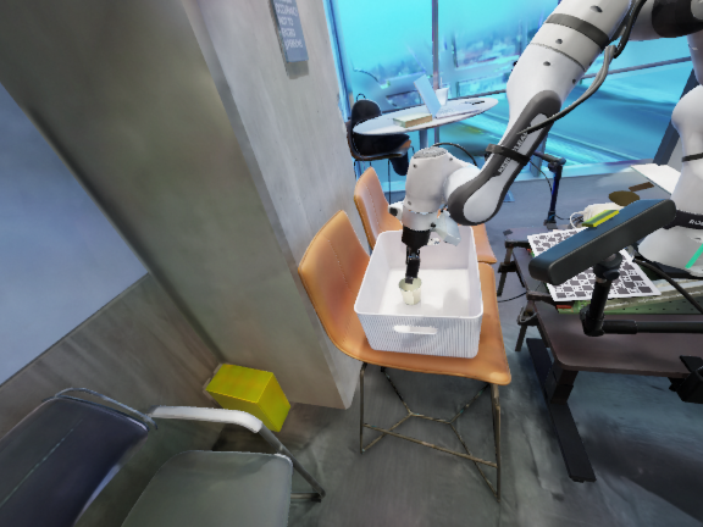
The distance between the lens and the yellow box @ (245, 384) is 1.25 m.
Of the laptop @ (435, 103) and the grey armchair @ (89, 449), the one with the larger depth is the laptop.
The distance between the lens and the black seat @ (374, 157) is 2.26 m.
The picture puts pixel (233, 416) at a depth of 0.76 m.
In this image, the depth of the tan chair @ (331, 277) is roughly 0.80 m.
